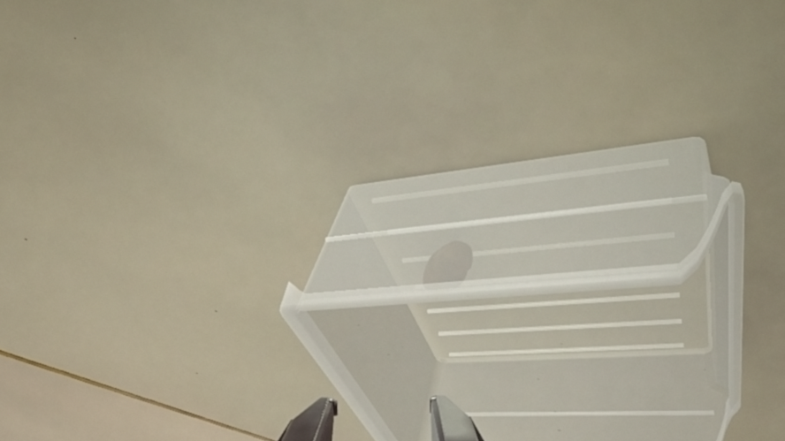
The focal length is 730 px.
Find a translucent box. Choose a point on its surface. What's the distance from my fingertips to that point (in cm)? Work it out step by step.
Where the fingertips would meet: pixel (384, 397), depth ≈ 16.7 cm
Translucent box: pixel (556, 320), depth ≈ 22.8 cm
Forward = object depth - fingertip depth = 22.8 - 16.7 = 6.1 cm
Right of the fingertips ≈ 5.4 cm
Down from the fingertips ≈ -1.7 cm
Total distance = sqrt(forward^2 + right^2 + down^2) = sqrt(6.1^2 + 5.4^2 + (-1.7)^2) = 8.3 cm
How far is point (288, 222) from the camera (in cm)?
21.8
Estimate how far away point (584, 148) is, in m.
0.175
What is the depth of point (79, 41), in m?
0.178
